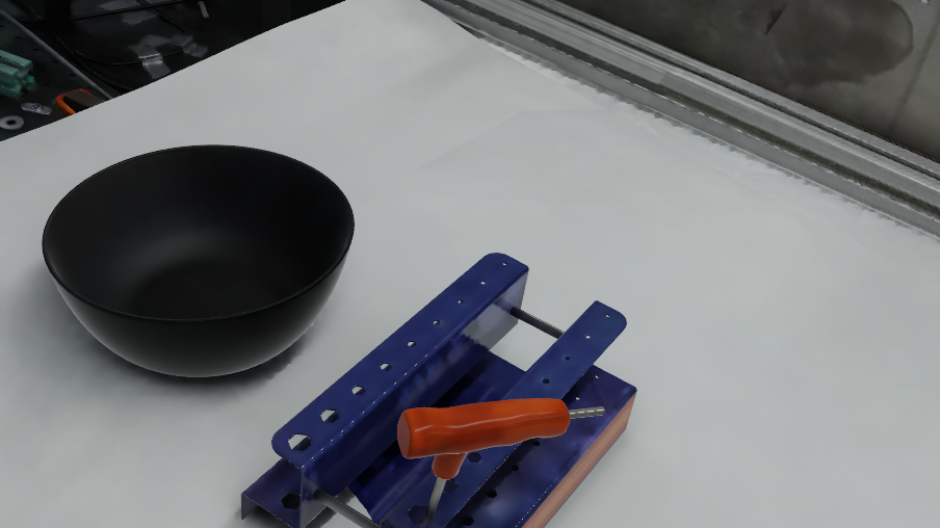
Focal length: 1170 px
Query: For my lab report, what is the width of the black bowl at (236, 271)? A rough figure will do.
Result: 6 inches
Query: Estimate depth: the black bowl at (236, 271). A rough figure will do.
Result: 29 inches
